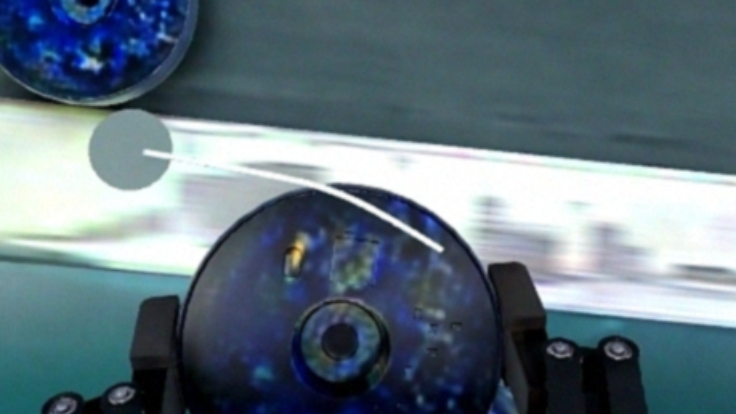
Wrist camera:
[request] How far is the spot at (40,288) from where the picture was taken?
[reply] It's about 10.0 inches away.
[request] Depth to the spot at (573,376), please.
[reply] Depth: 5.8 inches.
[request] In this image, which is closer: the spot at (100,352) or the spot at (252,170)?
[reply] The spot at (252,170) is closer to the camera.
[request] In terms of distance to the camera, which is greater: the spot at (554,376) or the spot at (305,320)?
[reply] Probably the spot at (305,320).
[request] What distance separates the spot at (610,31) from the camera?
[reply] Its depth is about 10.7 inches.
